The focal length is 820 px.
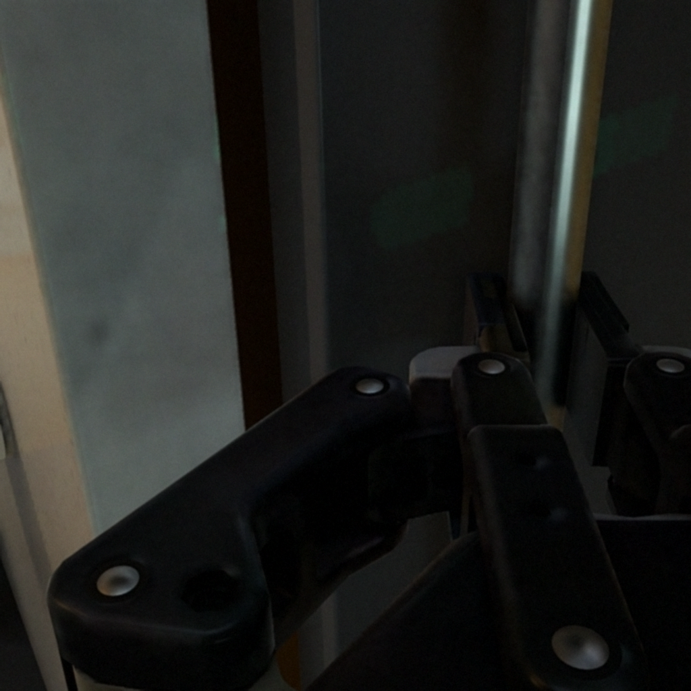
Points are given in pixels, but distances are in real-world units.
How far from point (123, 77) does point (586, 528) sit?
0.370ft

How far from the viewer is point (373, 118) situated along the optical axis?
0.152 metres

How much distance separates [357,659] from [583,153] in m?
0.090

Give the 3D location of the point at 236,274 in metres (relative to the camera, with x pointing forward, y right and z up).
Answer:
(0.579, -0.077, 0.050)

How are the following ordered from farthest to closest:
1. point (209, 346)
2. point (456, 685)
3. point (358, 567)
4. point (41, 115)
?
point (209, 346), point (41, 115), point (358, 567), point (456, 685)

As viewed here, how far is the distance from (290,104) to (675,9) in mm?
94

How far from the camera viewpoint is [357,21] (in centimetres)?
14.3

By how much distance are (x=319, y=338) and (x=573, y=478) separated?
0.084m

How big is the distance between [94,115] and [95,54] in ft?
0.034

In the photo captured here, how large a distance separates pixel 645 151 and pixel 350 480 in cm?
12.2

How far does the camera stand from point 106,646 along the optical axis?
8.1 cm

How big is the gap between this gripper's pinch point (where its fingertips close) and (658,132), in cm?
6.5

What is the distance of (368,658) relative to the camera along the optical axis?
0.079m

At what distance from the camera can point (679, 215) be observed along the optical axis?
0.212 meters

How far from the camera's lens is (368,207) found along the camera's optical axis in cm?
16.0

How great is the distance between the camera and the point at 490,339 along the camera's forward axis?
0.138 meters

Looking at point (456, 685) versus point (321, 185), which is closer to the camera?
point (456, 685)

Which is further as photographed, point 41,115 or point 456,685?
point 41,115

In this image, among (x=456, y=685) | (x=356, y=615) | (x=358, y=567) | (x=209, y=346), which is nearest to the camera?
(x=456, y=685)

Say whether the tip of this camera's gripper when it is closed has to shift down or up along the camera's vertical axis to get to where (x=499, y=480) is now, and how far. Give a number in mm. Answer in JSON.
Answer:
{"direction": "down", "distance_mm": 20}

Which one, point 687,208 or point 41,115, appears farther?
point 687,208

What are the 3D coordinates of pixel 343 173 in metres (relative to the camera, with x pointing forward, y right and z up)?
(0.154, 0.000, 0.032)

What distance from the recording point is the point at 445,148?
0.164 m

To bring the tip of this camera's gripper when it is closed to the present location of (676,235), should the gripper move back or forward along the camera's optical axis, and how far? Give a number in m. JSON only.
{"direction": "forward", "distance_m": 0.047}

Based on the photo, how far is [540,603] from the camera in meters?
0.076

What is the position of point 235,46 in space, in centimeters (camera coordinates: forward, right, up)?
(48.6, -6.5, 17.6)

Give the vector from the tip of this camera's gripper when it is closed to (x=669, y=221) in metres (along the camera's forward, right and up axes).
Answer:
(0.043, 0.046, 0.027)
